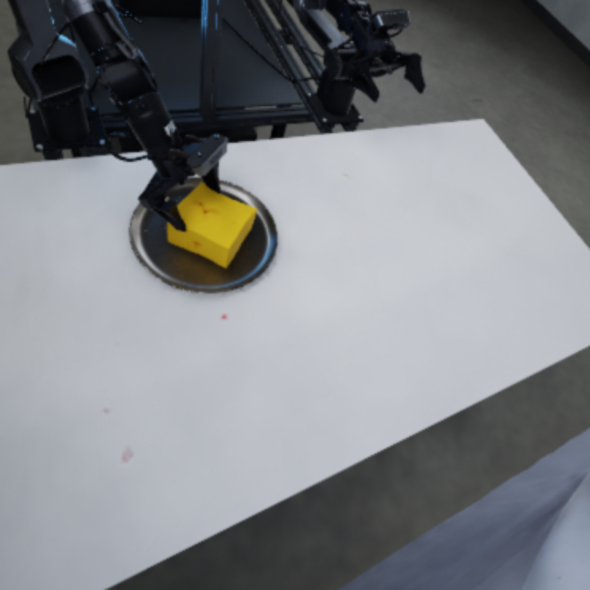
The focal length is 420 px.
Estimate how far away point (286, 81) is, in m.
1.14
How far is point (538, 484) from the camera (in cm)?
120.1
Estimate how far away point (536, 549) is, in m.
0.79
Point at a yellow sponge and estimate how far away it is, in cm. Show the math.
Position in the image: (227, 229)
Edges: (196, 253), (224, 195)
Size in the image = sqrt((224 - 196)**2 + (253 - 195)**2) = 64 px
True size ~ 11.5 cm
Distance from the camera = focal length * true size / size in the image = 420 * 11.5 / 64 = 75.5 cm
